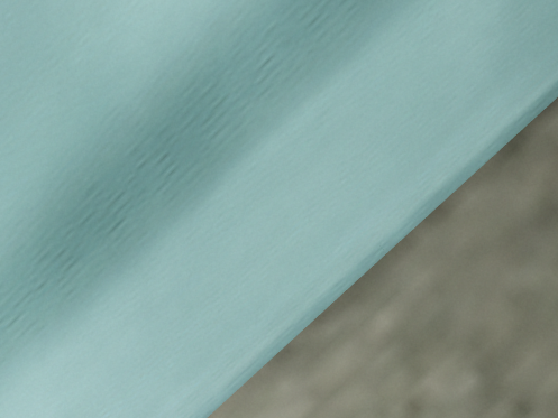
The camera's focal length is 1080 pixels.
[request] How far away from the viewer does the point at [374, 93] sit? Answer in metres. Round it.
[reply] Close to 0.19 m.
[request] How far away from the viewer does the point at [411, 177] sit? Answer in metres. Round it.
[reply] Close to 0.20 m.
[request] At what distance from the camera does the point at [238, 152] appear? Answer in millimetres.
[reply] Depth: 188 mm.
